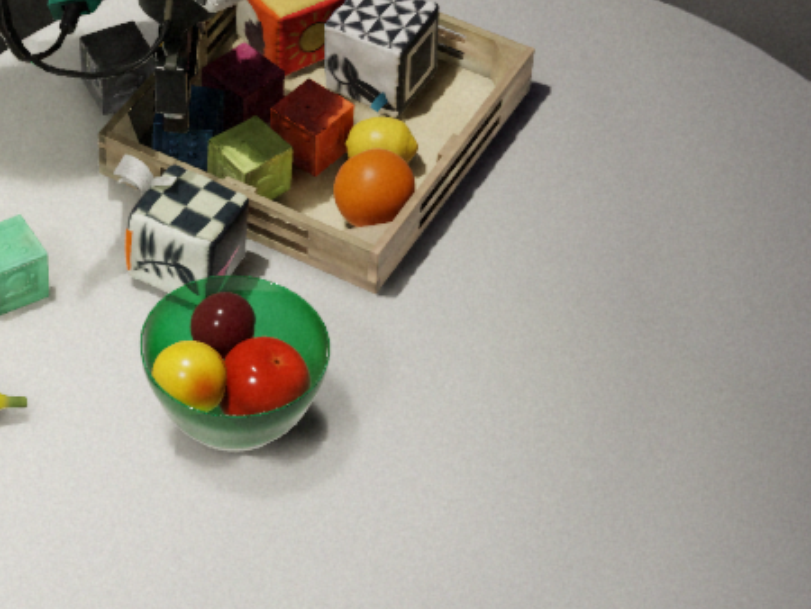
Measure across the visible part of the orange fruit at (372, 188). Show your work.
True span ≈ 7.1 cm
Edge pixels: (337, 206), (410, 170)
Span in pixels = sqrt((410 - 337)^2 + (206 - 170)^2) = 81 px
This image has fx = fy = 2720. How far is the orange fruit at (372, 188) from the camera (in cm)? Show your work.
Depth = focal length * true span / span in pixels = 2720 * 7.1 / 81 = 238.4 cm
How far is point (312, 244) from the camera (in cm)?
232.9
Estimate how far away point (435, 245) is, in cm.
237.2
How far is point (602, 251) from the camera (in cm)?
237.0
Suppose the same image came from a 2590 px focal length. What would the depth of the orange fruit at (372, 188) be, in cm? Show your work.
Depth = focal length * true span / span in pixels = 2590 * 7.1 / 81 = 227.0 cm
